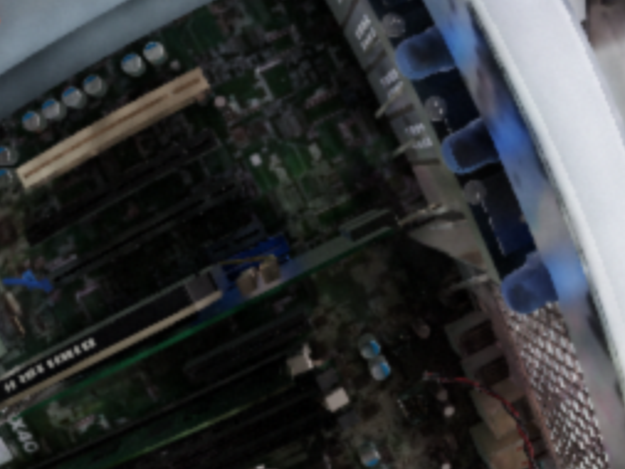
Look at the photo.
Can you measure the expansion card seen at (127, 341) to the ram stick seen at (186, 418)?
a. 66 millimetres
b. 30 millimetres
a.
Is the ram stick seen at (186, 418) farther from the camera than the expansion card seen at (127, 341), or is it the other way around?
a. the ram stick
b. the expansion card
a.
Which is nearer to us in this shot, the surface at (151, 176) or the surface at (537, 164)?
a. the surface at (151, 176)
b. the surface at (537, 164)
b.
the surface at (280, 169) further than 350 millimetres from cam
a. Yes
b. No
b.
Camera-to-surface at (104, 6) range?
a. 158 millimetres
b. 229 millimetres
b.
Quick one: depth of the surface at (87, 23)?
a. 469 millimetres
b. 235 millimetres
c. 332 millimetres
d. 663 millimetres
b.
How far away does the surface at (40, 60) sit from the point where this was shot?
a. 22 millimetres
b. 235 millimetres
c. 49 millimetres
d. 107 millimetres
b.
